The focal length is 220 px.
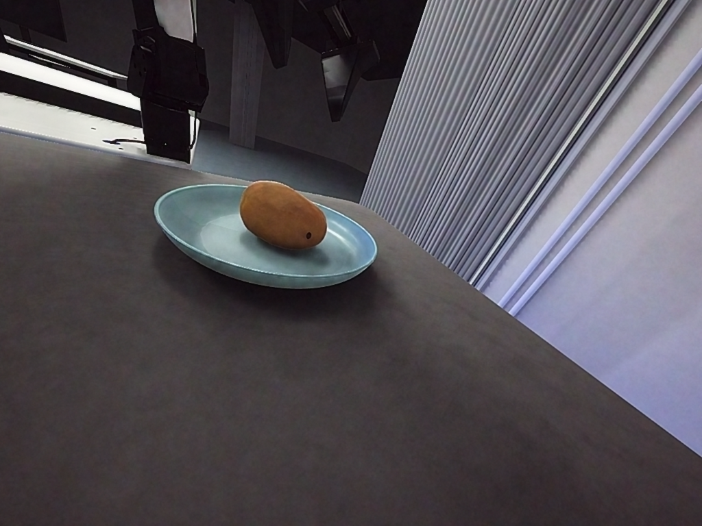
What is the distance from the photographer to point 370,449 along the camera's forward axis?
0.098m

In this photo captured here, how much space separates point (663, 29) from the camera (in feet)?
1.884

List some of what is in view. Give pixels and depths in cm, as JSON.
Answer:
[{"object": "potato", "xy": [277, 207], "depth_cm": 19.3}]

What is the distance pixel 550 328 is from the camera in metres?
0.761

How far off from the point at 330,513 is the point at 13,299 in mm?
172

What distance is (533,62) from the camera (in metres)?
0.806

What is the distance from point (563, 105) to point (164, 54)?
1077 millimetres

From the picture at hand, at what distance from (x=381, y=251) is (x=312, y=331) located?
0.187m

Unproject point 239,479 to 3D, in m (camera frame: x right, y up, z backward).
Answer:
(-0.039, -0.077, -0.078)

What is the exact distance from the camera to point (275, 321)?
0.471ft

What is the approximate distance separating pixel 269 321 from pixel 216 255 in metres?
0.079

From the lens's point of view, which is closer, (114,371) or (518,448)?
(114,371)

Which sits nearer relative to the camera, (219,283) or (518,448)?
(518,448)

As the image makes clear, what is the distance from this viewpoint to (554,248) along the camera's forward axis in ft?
2.477

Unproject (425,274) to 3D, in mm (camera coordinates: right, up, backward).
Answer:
(97, -15, -288)

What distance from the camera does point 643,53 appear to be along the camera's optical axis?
0.600 meters

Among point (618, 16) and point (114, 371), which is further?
point (618, 16)

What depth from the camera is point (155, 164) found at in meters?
0.327
